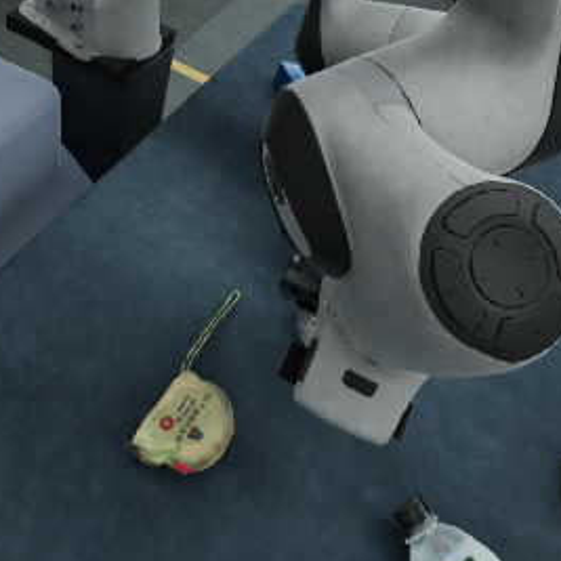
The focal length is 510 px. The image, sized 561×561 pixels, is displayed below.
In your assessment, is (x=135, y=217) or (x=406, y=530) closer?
(x=406, y=530)

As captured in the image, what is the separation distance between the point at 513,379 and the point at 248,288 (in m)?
0.312

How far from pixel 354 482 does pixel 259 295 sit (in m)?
0.196

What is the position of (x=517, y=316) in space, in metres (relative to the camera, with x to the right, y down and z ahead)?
(0.089, 0.011, 0.210)

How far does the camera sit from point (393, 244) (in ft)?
0.714

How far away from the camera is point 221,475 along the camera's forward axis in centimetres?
46.4

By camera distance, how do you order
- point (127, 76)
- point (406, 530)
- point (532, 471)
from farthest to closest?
point (127, 76)
point (532, 471)
point (406, 530)

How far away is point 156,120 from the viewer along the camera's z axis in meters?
0.900

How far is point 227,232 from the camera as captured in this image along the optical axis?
610 millimetres

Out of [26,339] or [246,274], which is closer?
[26,339]

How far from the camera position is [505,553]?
20.15 inches

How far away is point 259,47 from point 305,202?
0.735m

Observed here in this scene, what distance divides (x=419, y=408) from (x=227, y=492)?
0.705ft

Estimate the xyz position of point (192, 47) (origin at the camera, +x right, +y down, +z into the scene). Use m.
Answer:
(-0.405, -1.063, 2.143)

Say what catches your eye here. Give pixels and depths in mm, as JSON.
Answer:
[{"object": "yellow tape measure", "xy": [167, 435], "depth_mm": 427}]

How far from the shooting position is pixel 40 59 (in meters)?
1.790

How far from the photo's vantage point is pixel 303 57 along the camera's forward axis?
52.0 centimetres

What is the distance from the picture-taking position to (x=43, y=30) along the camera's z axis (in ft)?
2.235
